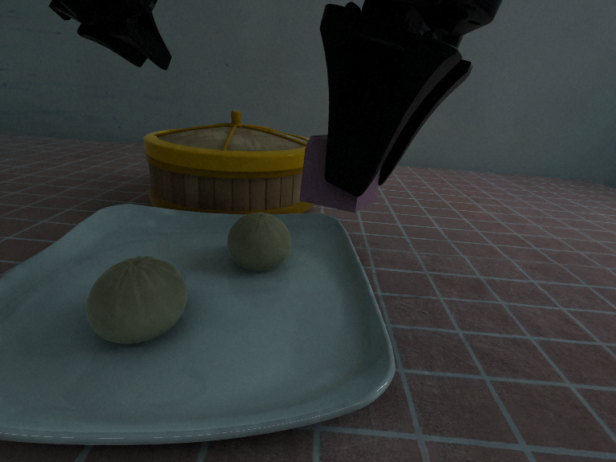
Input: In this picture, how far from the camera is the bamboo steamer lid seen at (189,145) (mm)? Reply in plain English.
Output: 363 millimeters or so.
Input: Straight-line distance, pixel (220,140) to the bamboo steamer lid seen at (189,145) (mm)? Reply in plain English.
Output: Around 34 millimeters.
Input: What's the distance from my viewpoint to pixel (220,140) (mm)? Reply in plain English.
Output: Its depth is about 376 millimeters.
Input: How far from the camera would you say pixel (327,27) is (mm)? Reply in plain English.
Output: Roughly 131 millimeters.
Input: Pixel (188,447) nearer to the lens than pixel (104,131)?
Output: yep
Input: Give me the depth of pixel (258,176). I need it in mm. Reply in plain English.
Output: Around 359 millimeters.
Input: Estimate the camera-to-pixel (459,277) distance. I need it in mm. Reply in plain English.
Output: Pixel (459,277) sits about 297 millimeters away.
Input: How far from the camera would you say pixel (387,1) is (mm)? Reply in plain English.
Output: It's about 109 millimeters away.
